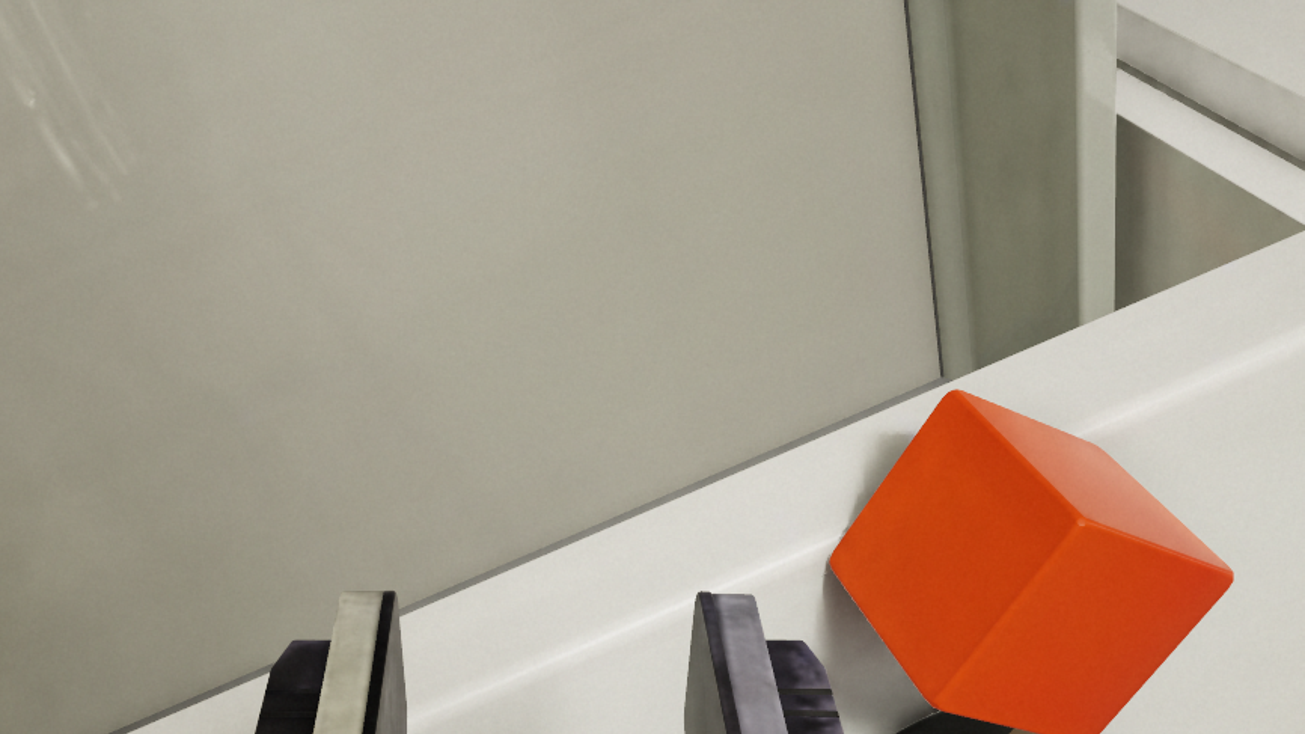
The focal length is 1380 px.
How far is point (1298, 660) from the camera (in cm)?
39.2
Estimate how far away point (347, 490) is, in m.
0.51
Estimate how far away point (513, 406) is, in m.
0.50
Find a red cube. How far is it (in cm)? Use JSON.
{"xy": [1019, 567], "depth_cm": 26.4}
